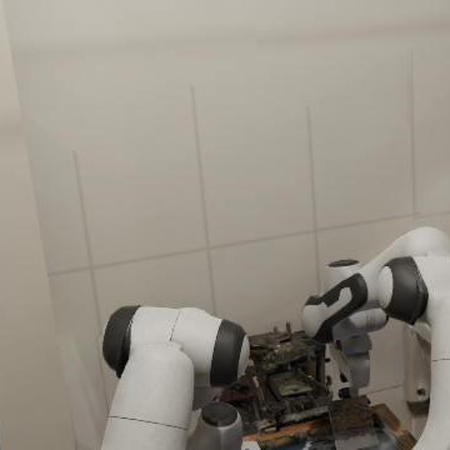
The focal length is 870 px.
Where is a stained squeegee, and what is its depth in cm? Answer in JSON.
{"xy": [341, 414], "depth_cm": 202.7}
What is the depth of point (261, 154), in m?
2.499
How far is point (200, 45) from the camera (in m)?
2.354
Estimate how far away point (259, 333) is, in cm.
264.9
